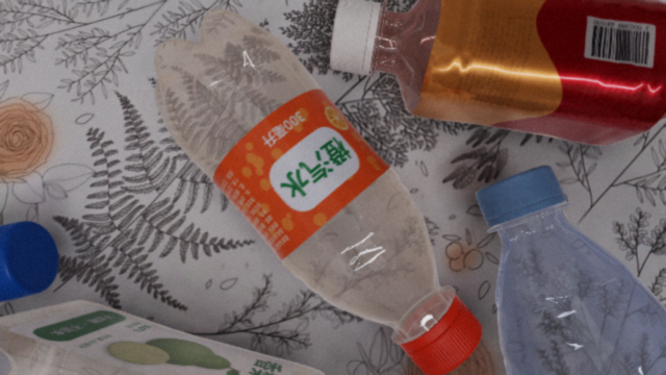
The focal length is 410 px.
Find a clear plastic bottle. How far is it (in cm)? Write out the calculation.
Location: (266, 104)
Opposite edges: (185, 39), (438, 336)
Size in the image = sqrt((438 - 185)^2 + (336 - 39)^2) = 390 px
Real size: about 14.2 cm
Distance from the camera = focal length * real size / size in the image = 410 * 14.2 / 390 = 14.9 cm
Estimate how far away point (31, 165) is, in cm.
20.3
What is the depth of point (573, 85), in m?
0.151
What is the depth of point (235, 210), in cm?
19.8
